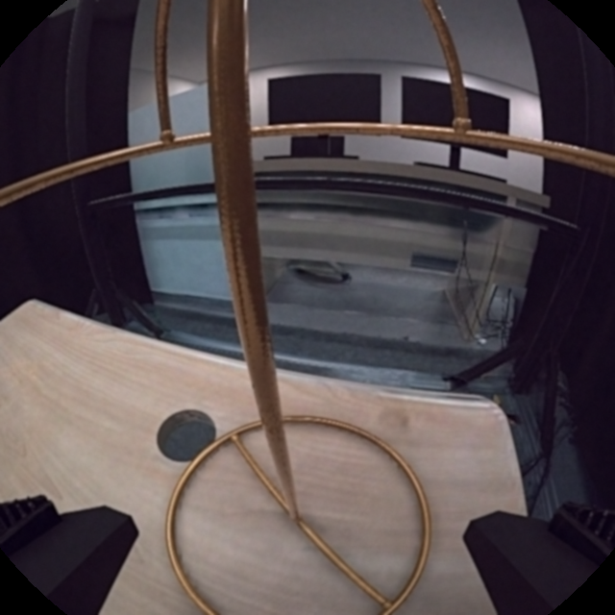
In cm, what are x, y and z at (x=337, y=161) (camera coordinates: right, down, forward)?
(12.0, -57.5, 95.3)

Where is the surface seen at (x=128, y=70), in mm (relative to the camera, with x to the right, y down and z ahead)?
(-963, -1273, 804)

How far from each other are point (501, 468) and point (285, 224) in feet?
3.80

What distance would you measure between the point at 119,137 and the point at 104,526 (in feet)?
5.58

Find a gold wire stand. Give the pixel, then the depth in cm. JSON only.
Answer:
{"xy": [223, 79], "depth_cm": 2.3}

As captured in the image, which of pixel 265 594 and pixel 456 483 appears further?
pixel 456 483

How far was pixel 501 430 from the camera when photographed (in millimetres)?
160

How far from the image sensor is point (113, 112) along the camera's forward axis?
3.035 ft

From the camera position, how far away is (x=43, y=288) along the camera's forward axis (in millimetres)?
1028

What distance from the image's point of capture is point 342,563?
94 millimetres

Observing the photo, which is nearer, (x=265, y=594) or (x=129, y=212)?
(x=265, y=594)

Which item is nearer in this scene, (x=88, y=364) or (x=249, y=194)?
(x=249, y=194)

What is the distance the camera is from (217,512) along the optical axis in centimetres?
12.2

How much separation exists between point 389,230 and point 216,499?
110.4cm

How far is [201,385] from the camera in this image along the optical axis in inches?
8.40

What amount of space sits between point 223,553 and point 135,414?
5.25 inches

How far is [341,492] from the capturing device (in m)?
0.14

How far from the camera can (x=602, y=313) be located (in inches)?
26.88
